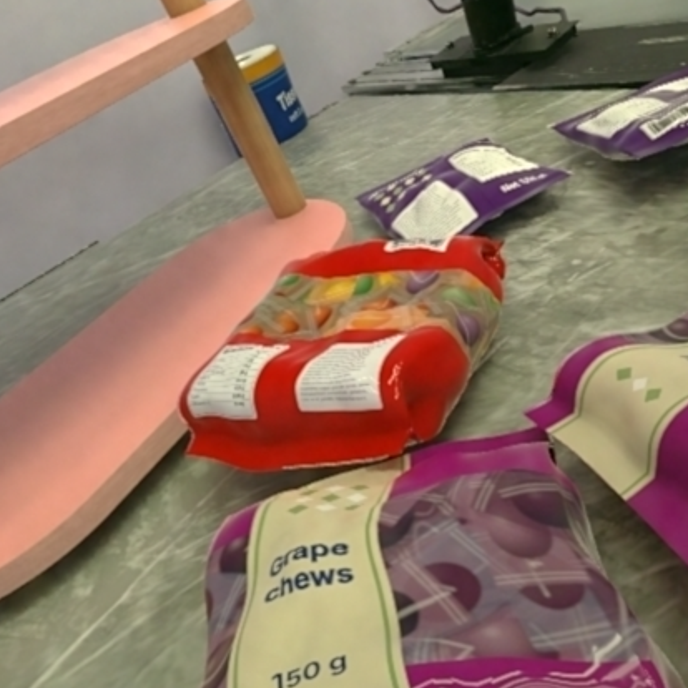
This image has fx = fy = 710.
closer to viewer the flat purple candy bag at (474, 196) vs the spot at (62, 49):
the flat purple candy bag at (474, 196)
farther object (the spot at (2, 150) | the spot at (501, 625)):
the spot at (2, 150)
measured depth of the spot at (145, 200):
93.8 cm
